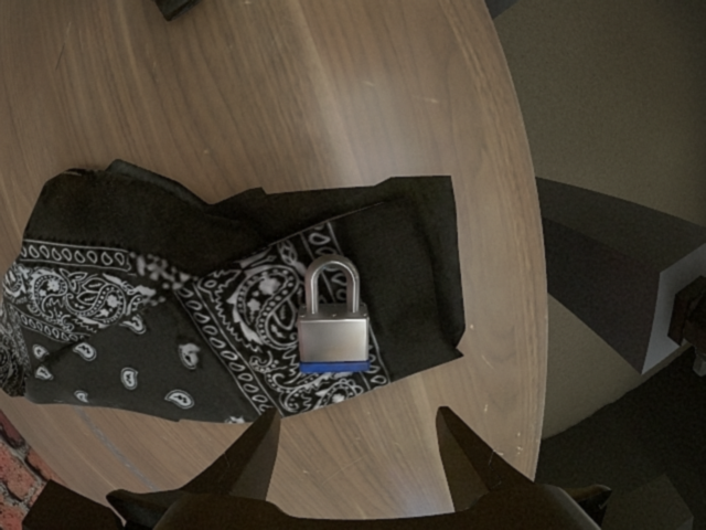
Of the padlock seen at (x=340, y=349) and point (x=654, y=236), the lower depth value goes to the padlock seen at (x=340, y=349).
Along the camera's viewing axis, point (x=246, y=398) is 20.9 centimeters out.
Checking point (x=323, y=511) against point (x=295, y=351), the farther from the camera turns out to be point (x=323, y=511).
The depth of point (x=479, y=292) is 20.7 centimeters.
In camera coordinates, point (x=186, y=330) has a depth of 19.4 centimeters.
